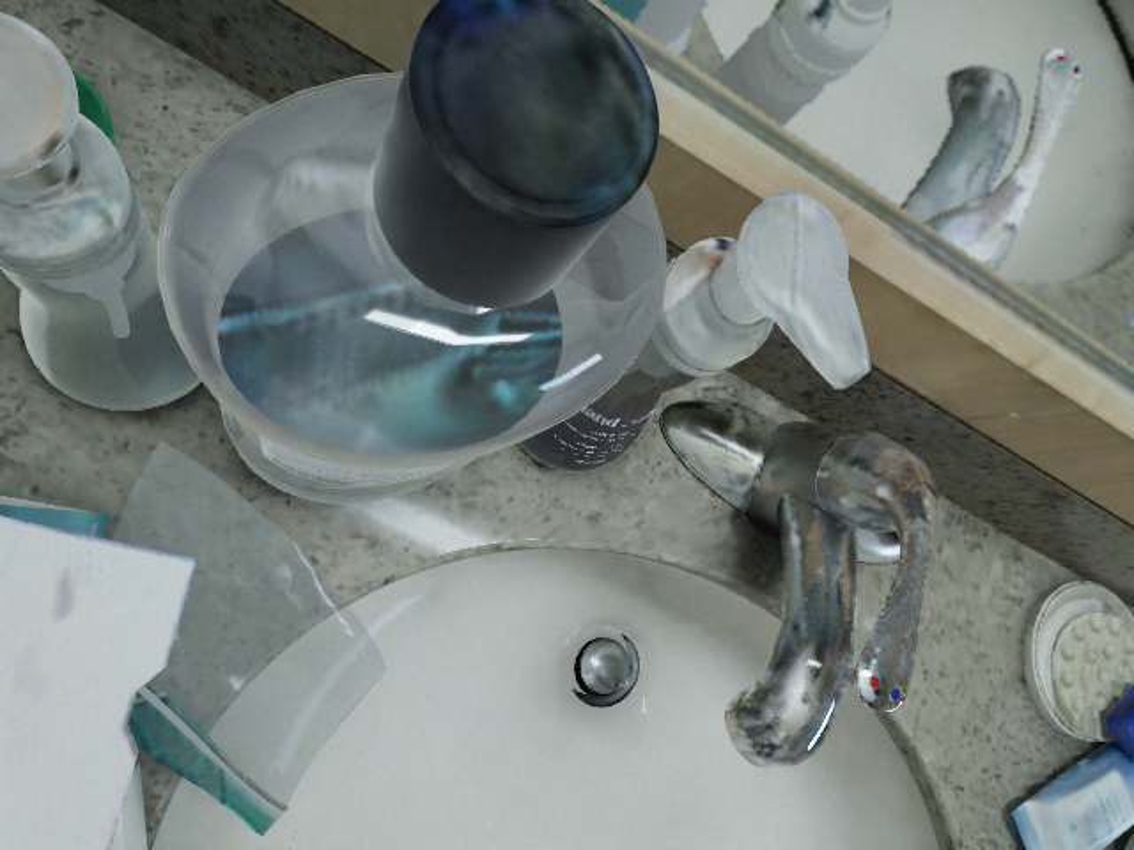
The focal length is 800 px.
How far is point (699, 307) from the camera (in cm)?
25.2
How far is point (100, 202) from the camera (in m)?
0.202
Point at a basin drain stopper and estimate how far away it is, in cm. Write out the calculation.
Location: (603, 652)
Opposite edges: (604, 637), (604, 693)
Apparent size = 693 - 637 = 56 px
True size: about 3.6 cm
Distance from the camera = focal length * true size / apparent size = 800 * 3.6 / 56 = 51.4 cm
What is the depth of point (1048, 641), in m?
0.465
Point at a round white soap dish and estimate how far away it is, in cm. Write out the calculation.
Location: (1058, 643)
Opposite edges: (1078, 580), (1078, 738)
Apparent size = 738 - 580 = 158 px
True size: about 9.0 cm
Distance from the camera = focal length * true size / apparent size = 800 * 9.0 / 158 = 45.6 cm
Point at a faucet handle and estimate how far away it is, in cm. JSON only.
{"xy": [879, 489], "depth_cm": 33.6}
